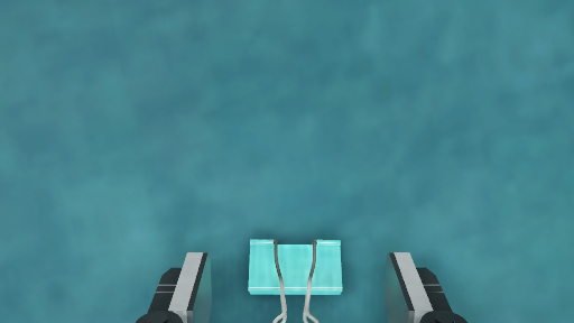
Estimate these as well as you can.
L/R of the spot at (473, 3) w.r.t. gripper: right
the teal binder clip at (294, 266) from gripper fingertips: 1.0 cm
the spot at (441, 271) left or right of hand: right
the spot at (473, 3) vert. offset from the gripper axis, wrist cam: up 8.4 cm
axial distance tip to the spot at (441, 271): 1.7 cm
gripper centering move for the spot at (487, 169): right 6.7 cm and up 2.9 cm
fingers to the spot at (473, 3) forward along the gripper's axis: 4.1 cm
